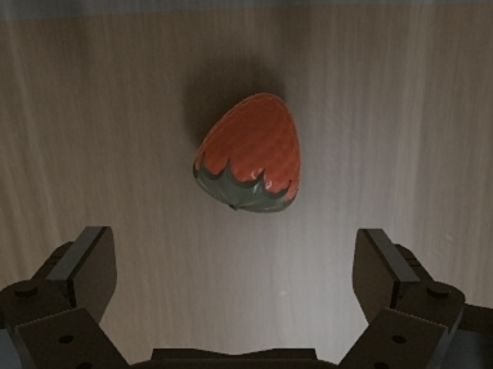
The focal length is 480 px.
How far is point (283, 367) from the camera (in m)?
0.086
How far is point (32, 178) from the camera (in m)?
0.220
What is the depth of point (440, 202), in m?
0.231
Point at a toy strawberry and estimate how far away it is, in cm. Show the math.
Position in the image: (264, 181)
Opposite edges: (247, 99), (247, 210)
Size in pixels = 210 - 99 = 111 px
Physical size ~ 4.5 cm
Depth = focal length * physical size / size in pixels = 480 * 4.5 / 111 = 19.5 cm
